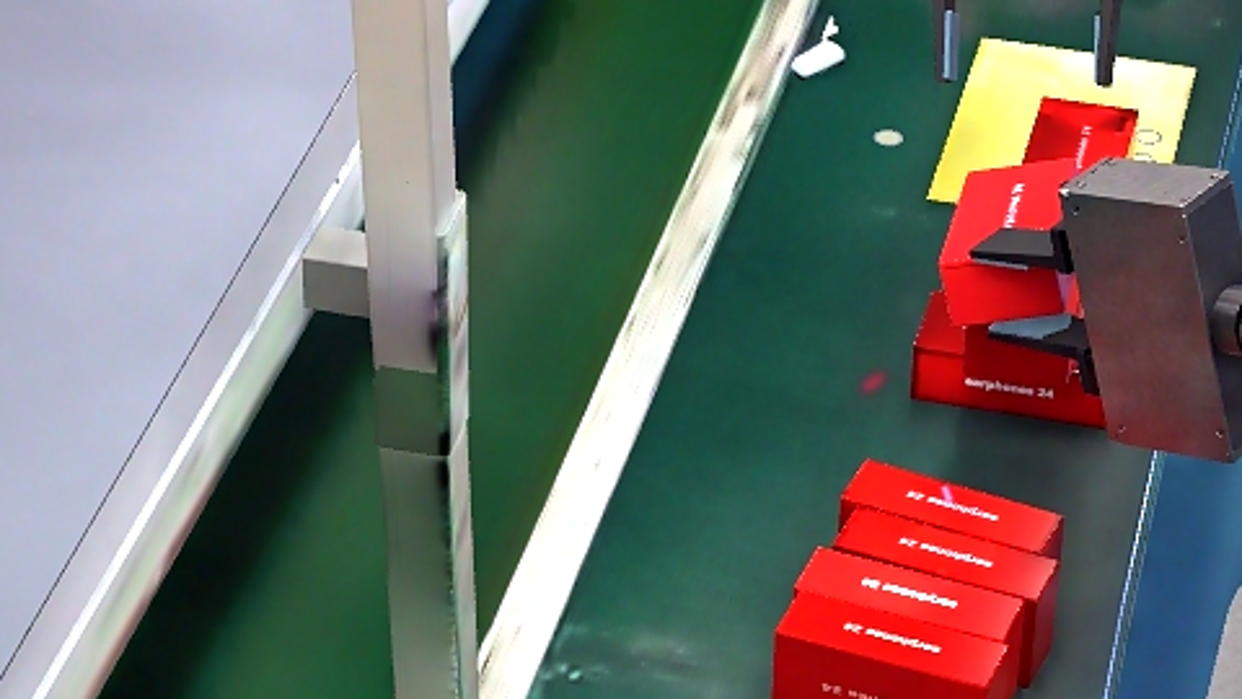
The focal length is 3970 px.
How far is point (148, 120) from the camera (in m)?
1.911
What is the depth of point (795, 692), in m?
2.179
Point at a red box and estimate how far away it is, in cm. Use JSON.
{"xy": [984, 519], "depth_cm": 224.5}
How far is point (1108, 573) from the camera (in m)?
2.315
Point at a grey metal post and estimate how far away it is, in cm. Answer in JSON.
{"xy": [412, 407], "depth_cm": 192.7}
